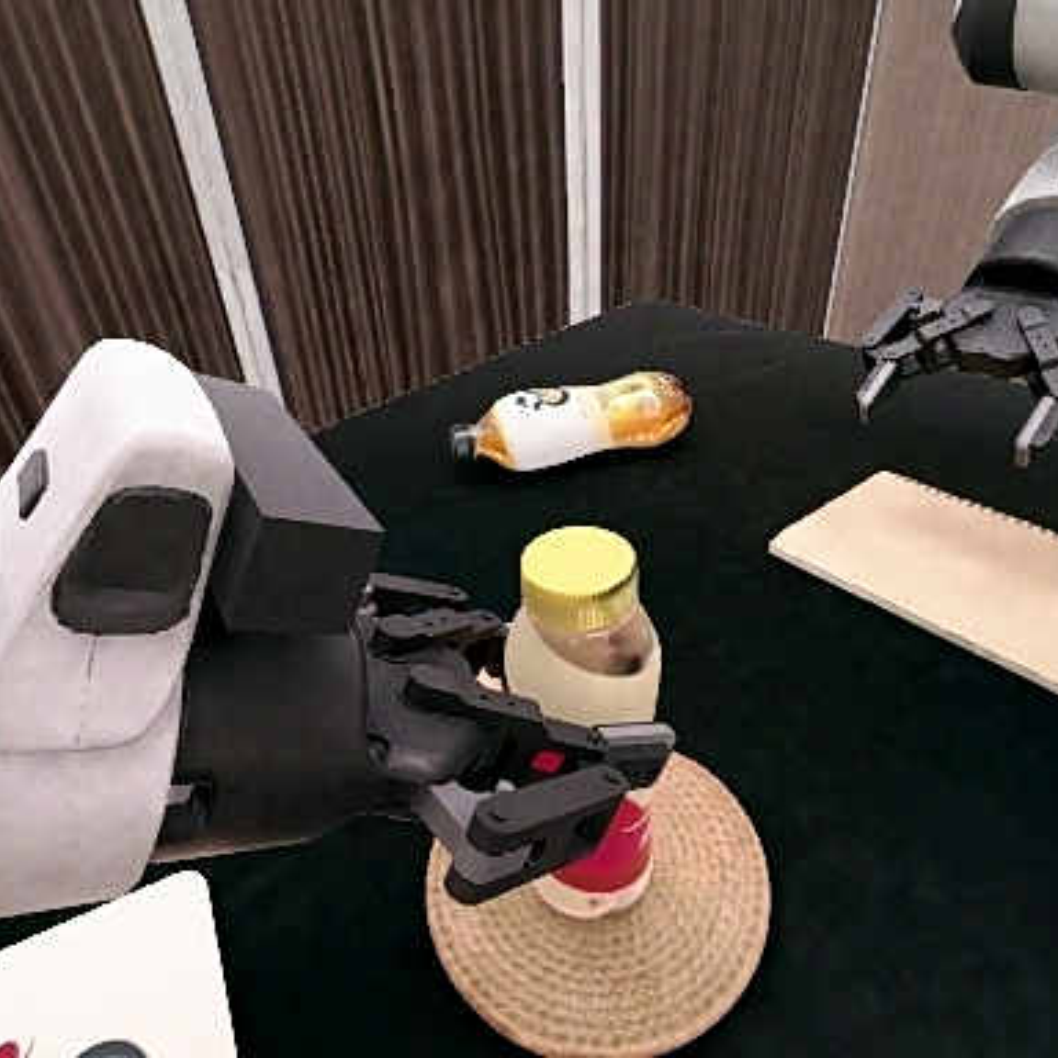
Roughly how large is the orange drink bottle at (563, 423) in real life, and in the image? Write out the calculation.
Actual size ≈ 19.8 cm
Edge pixels: (471, 439), (691, 403)
Apparent size = sqrt((691 - 471)^2 + (439 - 403)^2) = 223 px
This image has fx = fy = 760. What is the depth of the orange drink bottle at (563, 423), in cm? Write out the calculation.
Distance = focal length * actual size / apparent size = 760 * 19.8 / 223 = 67.5 cm
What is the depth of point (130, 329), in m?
1.094
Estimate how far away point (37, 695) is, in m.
0.141
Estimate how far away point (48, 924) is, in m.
0.356
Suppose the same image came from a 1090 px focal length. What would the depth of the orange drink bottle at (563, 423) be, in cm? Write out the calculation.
Distance = focal length * actual size / apparent size = 1090 * 19.8 / 223 = 96.8 cm
